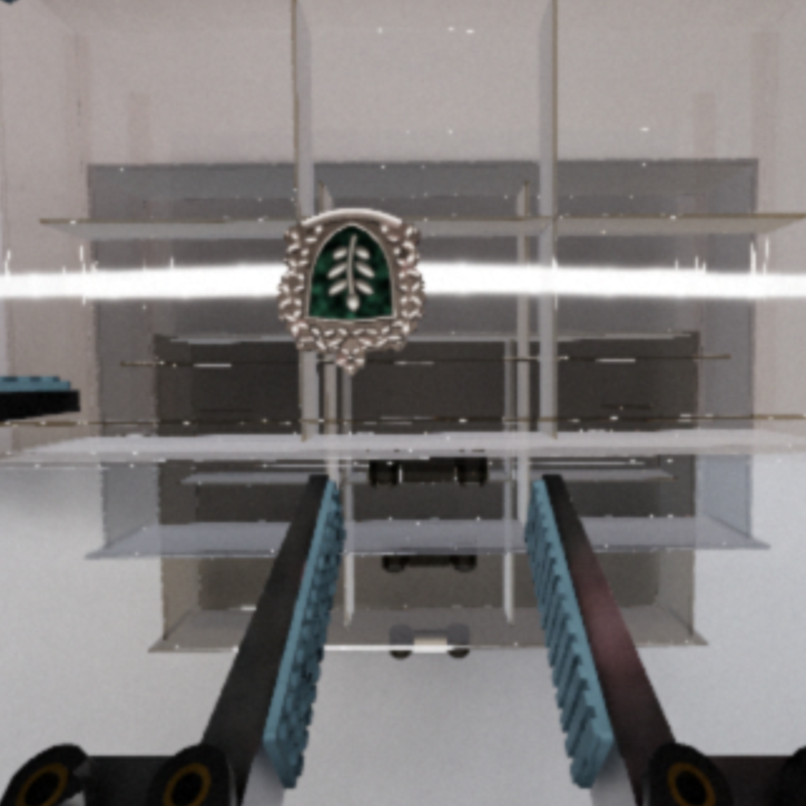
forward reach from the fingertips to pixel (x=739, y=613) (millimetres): 38
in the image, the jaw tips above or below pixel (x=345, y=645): above
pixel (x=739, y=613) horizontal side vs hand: right
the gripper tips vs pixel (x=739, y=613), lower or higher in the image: higher
